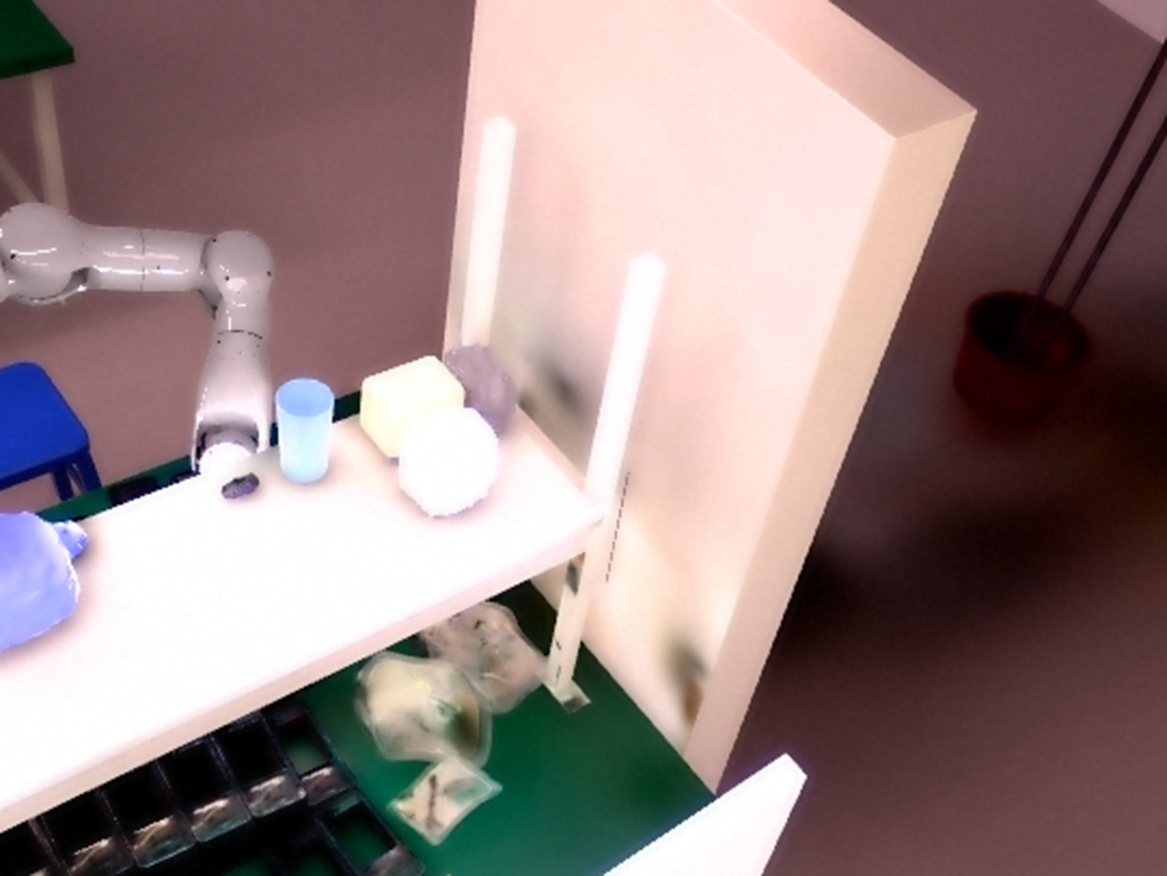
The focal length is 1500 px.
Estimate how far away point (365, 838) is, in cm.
210.0
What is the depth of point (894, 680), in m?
3.402
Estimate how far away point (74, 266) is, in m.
2.147
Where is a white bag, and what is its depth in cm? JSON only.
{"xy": [436, 471], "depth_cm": 187.7}
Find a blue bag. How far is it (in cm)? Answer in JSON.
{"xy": [16, 598], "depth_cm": 165.6}
